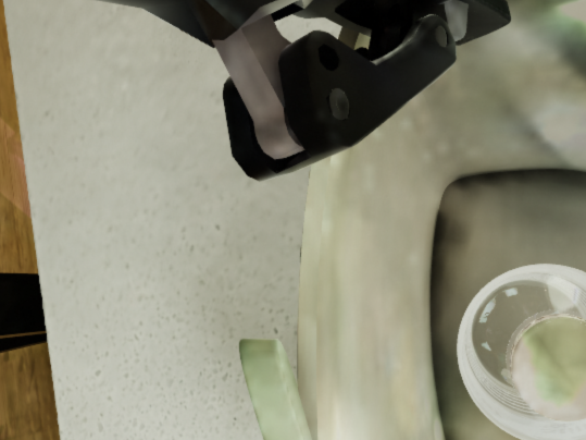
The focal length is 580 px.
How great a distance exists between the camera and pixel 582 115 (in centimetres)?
25.9

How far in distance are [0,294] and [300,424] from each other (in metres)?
0.895

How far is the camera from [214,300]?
0.402 metres

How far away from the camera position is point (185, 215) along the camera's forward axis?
1.362 ft

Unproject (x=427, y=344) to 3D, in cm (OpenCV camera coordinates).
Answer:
(8.0, 7.4, 33.9)

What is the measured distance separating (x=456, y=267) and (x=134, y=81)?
0.272m

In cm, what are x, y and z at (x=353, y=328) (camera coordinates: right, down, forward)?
(2.3, 4.0, 21.3)

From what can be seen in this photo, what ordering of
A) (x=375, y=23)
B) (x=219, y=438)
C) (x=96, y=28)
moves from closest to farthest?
(x=375, y=23), (x=219, y=438), (x=96, y=28)

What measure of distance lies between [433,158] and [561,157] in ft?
0.256

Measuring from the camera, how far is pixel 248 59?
4.23 inches

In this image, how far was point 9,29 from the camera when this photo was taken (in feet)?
1.572

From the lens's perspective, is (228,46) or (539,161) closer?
(228,46)

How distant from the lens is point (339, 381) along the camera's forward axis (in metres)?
0.197

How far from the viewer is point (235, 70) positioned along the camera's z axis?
11.1 centimetres

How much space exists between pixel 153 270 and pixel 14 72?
0.673ft

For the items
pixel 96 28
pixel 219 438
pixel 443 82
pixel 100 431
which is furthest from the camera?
pixel 96 28

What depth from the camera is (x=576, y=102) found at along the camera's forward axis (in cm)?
24.7

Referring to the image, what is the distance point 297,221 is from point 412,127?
0.148 m

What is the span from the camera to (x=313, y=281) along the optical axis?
0.183 metres

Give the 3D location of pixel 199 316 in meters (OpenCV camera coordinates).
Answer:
(-0.064, 0.066, 0.404)

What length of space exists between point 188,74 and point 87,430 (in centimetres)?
26.3

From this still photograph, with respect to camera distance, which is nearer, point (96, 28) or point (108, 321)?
point (108, 321)
